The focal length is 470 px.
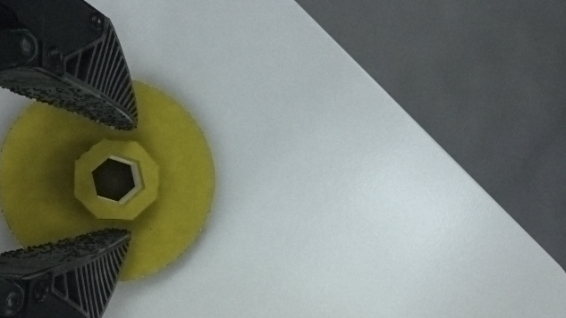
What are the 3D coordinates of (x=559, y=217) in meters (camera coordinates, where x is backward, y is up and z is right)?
(-1.517, -0.189, 0.887)

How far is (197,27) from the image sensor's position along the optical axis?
230 mm

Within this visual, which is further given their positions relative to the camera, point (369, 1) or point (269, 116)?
point (369, 1)

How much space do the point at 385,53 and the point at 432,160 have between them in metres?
1.021

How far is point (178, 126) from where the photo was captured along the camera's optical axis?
210 millimetres

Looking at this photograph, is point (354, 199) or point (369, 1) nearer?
point (354, 199)

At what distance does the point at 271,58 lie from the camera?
24.5 centimetres

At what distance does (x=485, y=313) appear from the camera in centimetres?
29.9

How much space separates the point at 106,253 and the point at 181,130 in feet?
0.229

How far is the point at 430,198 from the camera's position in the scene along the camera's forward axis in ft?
0.931

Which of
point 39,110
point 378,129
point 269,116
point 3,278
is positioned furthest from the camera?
point 378,129

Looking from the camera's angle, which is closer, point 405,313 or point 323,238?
point 323,238

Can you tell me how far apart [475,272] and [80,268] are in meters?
0.245

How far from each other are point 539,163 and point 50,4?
1615mm

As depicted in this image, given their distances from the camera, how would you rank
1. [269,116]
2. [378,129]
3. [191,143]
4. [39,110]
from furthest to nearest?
1. [378,129]
2. [269,116]
3. [191,143]
4. [39,110]

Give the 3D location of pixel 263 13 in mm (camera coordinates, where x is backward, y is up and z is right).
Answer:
(-244, 74, -10)

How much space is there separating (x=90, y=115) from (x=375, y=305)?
183 mm

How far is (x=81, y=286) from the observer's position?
140 millimetres

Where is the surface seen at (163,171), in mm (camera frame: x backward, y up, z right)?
(-207, -6, -53)

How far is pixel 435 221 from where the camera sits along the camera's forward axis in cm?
28.5

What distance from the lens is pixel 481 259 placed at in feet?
0.980

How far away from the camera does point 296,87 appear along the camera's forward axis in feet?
0.821
